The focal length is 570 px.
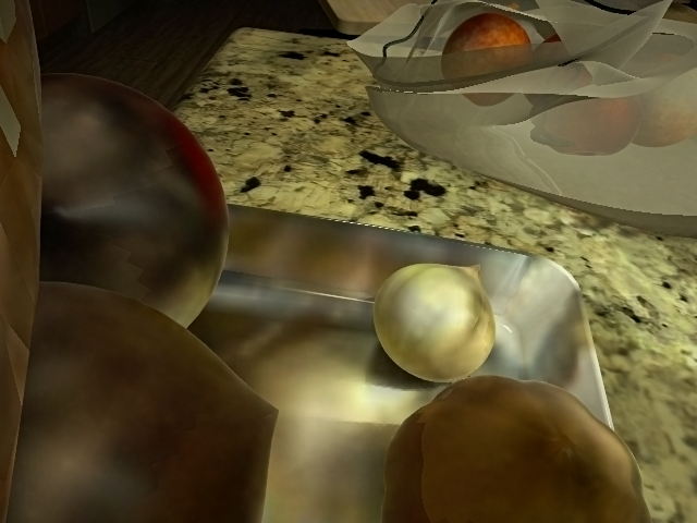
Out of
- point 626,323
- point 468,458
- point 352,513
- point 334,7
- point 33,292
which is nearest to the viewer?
point 33,292

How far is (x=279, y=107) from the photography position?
424 millimetres

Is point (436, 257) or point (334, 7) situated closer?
point (436, 257)

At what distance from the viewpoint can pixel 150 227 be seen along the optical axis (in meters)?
0.173

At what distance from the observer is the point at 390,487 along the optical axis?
5.92 inches

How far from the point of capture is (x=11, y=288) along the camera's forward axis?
0.264 ft

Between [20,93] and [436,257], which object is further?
[436,257]

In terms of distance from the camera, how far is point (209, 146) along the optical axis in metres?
0.368

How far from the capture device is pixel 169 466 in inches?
4.10

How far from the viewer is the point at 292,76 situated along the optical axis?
47.1cm

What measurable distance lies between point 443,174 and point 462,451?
0.837 ft

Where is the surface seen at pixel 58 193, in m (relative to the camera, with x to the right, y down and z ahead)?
(-0.079, -0.019, 0.157)

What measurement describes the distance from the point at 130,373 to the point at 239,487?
3.3cm

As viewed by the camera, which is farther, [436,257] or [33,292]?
[436,257]

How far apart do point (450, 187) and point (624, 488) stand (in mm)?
244

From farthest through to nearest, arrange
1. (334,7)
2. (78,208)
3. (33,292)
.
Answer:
(334,7), (78,208), (33,292)

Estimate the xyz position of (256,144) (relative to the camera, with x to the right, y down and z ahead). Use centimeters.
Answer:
(-6.0, -7.7, 37.6)

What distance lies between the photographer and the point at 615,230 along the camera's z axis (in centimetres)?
33.8

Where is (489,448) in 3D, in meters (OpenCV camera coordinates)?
(0.033, 0.044, 0.135)

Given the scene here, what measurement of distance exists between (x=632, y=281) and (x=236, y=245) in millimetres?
204

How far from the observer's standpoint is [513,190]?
36.3 centimetres

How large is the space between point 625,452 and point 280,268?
0.530 feet
